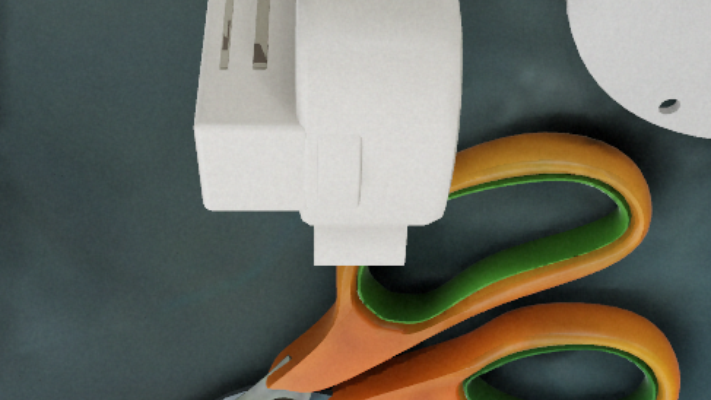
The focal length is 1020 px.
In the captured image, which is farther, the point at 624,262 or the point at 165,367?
the point at 165,367

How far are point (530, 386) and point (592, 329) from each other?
34mm

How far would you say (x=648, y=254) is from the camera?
0.746ft

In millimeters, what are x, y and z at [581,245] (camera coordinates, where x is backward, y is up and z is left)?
(-218, -10, -48)

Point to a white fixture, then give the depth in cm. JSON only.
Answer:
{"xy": [300, 31], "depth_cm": 12.0}

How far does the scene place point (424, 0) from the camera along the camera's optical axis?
122 millimetres

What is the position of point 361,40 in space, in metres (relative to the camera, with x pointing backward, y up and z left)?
(-0.119, 0.019, -0.001)

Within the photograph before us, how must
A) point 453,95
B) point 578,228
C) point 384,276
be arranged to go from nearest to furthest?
point 453,95
point 578,228
point 384,276

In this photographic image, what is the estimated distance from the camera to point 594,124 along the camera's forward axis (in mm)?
210

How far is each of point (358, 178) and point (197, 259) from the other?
5.08 inches

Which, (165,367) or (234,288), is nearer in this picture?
(234,288)

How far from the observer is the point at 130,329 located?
0.878ft

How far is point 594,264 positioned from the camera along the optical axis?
216 millimetres

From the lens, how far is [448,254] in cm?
23.6

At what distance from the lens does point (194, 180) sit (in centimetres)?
23.5

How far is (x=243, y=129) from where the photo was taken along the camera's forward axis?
122 mm

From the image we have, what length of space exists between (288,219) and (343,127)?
0.383 ft

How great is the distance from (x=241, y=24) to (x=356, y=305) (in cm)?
11.2
